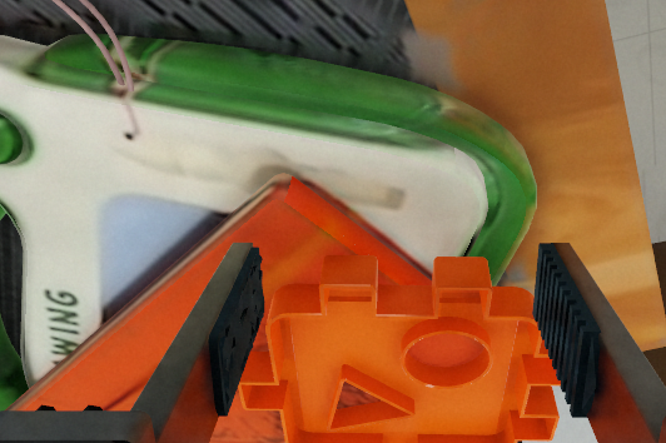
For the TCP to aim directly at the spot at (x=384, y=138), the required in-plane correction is 0.2 inches to the left and 1.3 inches up.
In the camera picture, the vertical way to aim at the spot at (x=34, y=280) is down.
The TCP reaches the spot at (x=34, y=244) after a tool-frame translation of 5.3 inches to the left, 0.4 inches down and 1.6 inches forward.
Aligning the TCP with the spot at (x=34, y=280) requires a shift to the left.
